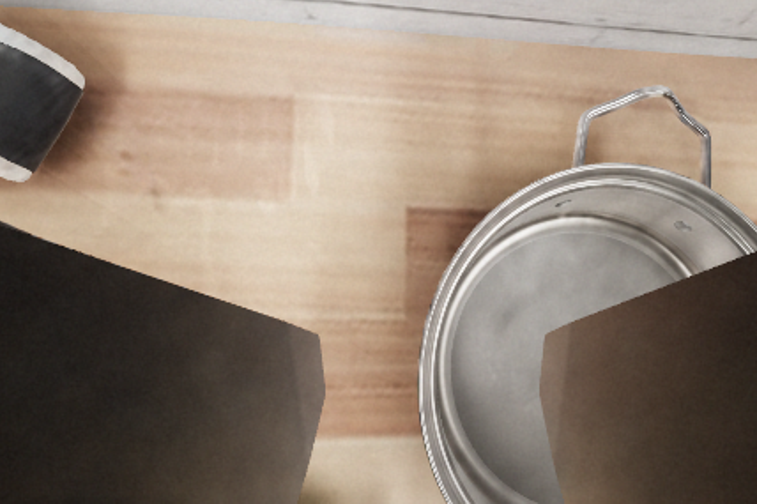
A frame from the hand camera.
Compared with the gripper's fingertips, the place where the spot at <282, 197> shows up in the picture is higher.
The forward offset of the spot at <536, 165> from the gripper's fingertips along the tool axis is 3.4 inches.
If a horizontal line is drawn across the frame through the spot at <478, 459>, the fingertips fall above it.
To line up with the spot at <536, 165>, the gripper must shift right.
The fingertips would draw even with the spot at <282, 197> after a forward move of 2.8 inches.
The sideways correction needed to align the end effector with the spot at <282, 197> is 1.6 inches to the left.
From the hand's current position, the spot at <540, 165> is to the right.
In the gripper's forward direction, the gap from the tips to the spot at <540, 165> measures 3.4 inches.
